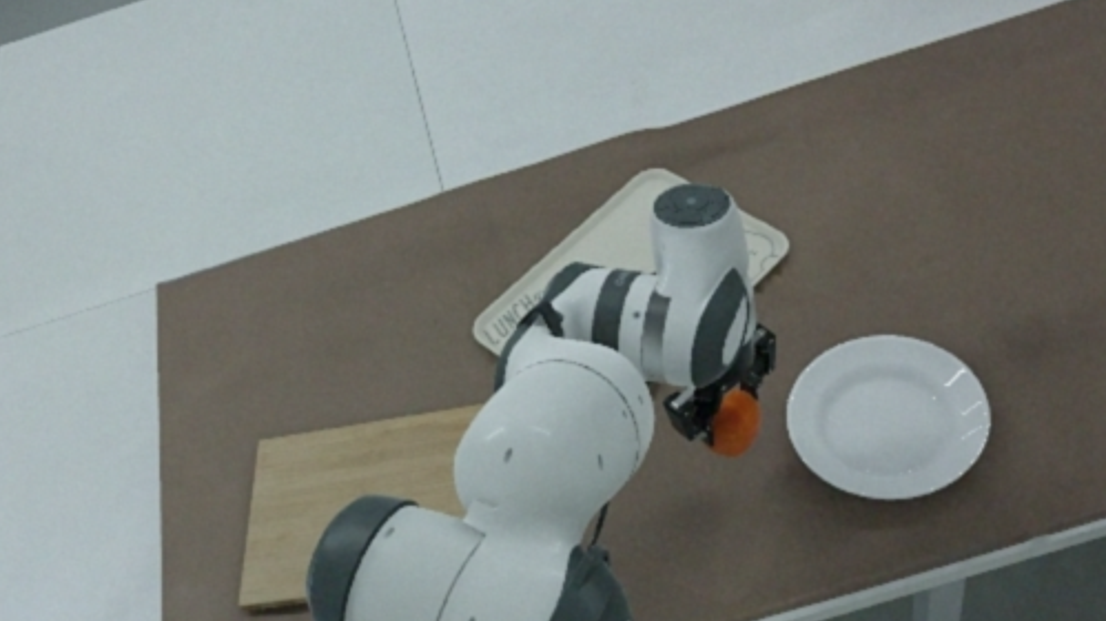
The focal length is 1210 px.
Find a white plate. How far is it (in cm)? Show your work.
Location: (865, 435)
Edge pixels: (787, 416), (990, 416)
Size in the image = 990 − 787 = 203 px
Actual size ≈ 22.4 cm
Depth = focal length × actual size / size in the image = 1210 × 22.4 / 203 = 133.5 cm
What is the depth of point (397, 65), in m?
2.039
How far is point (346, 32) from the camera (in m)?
2.126
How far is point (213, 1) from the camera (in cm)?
227.5
